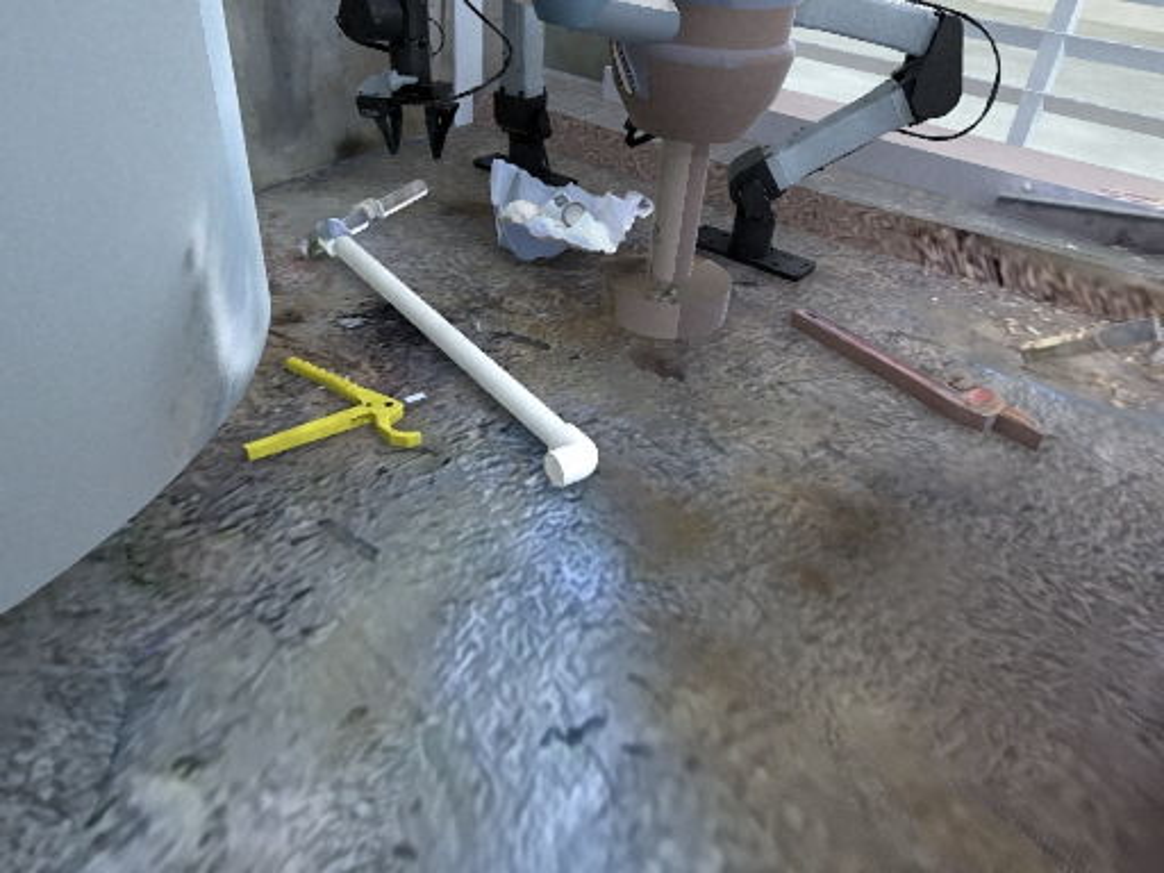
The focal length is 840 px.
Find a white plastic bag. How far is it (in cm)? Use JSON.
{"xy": [614, 212], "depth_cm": 125.5}
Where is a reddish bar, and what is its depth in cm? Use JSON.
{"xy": [953, 401], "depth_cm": 97.1}
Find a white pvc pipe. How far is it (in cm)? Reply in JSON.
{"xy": [569, 458], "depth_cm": 81.3}
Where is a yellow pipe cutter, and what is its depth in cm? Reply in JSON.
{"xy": [367, 401], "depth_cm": 90.0}
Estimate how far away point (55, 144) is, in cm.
36.8
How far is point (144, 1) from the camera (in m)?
0.411
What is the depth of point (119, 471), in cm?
45.0
